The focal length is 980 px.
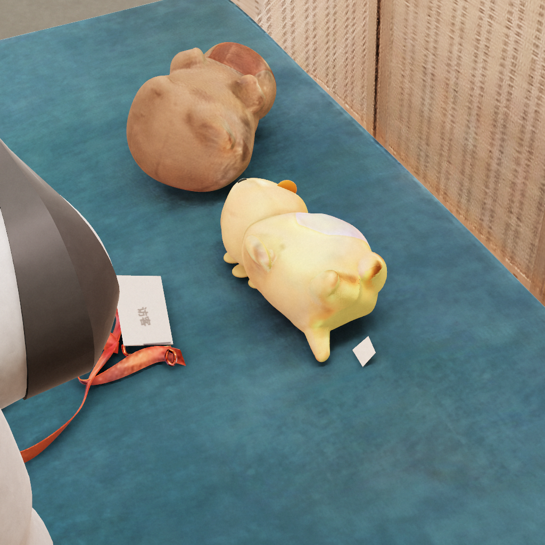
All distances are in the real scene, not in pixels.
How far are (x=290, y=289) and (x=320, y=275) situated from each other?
4.4 cm

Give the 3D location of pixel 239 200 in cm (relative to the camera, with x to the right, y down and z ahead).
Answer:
(-3.3, -7.1, 96.8)

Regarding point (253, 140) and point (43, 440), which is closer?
point (43, 440)

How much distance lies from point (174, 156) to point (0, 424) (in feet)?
2.448

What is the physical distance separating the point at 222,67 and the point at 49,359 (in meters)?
0.762

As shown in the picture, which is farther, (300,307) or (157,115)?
(157,115)

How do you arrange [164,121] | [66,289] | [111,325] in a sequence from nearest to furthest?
[66,289]
[111,325]
[164,121]

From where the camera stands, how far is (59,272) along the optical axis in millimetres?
417

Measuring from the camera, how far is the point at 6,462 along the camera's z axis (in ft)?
1.139

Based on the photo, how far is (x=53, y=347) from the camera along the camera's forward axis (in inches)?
16.70

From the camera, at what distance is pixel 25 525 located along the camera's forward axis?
36.5cm

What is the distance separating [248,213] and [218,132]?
13.8 cm

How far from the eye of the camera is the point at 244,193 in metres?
0.969

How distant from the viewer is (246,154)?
1.095 meters

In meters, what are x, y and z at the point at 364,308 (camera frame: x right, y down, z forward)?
(0.087, 0.034, 0.926)

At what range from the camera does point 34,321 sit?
0.415 metres

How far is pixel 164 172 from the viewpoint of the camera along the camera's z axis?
1.088 meters
